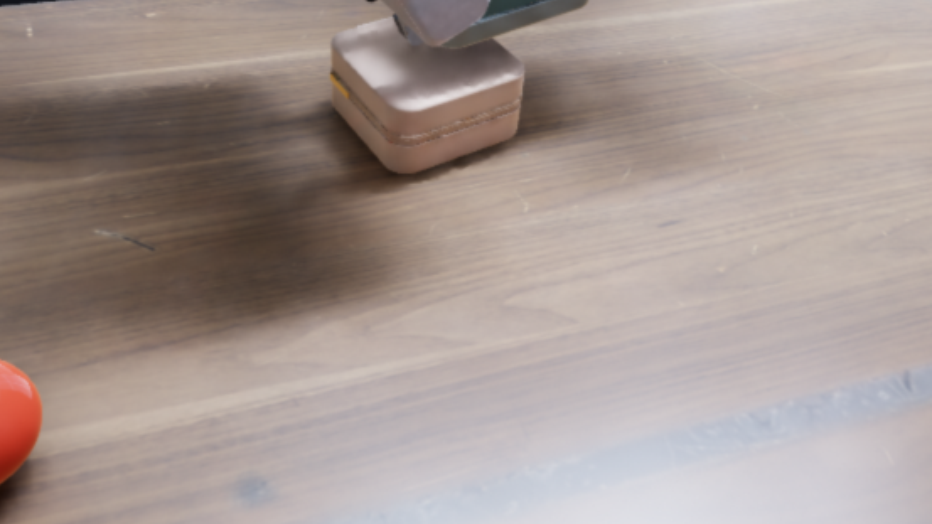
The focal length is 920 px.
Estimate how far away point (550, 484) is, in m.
0.40
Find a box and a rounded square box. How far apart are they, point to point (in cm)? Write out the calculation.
Box: pixel (491, 22), depth: about 53.8 cm
Rounded square box: pixel (472, 85), depth: about 55.1 cm
Gap in the image plane: about 3.7 cm
Depth gap = 55.1 - 53.8 = 1.3 cm
Total distance = sqrt(gap in the image plane^2 + depth gap^2) = sqrt(3.7^2 + 1.3^2) = 3.9 cm
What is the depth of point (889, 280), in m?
0.51
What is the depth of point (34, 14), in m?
0.68
